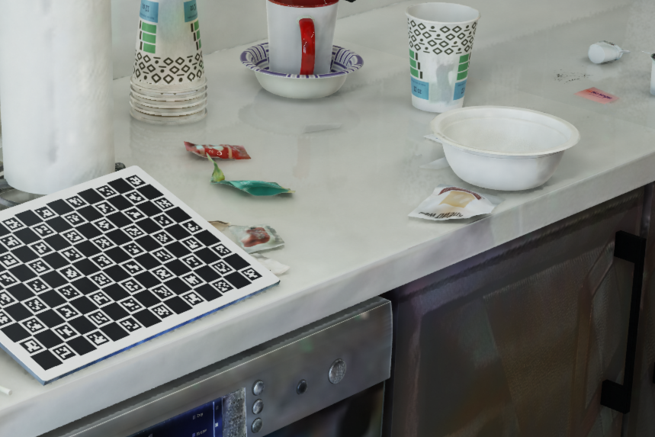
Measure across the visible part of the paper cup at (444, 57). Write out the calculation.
Real span: about 7.1 cm
Opposite edges: (409, 57), (470, 57)
Apparent span = 470 - 409 = 61 px
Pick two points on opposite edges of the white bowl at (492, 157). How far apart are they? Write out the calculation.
Real span: about 12.7 cm
Opposite edges: (442, 145), (564, 151)
Apparent span = sqrt((564 - 442)^2 + (151 - 145)^2) = 122 px
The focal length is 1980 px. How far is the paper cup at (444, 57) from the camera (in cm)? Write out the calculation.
Depth = focal length * real span / apparent span = 1980 * 7.1 / 61 = 230.5 cm
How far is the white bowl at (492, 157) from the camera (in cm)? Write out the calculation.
Depth = focal length * real span / apparent span = 1980 * 12.7 / 122 = 206.1 cm
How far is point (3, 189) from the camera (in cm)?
205.9
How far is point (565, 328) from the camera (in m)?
2.22
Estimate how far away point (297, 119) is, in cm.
230.8
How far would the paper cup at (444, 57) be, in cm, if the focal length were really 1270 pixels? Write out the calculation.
Depth = focal length * real span / apparent span = 1270 * 7.1 / 61 = 147.8 cm
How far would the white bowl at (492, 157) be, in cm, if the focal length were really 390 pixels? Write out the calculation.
Depth = focal length * real span / apparent span = 390 * 12.7 / 122 = 40.6 cm
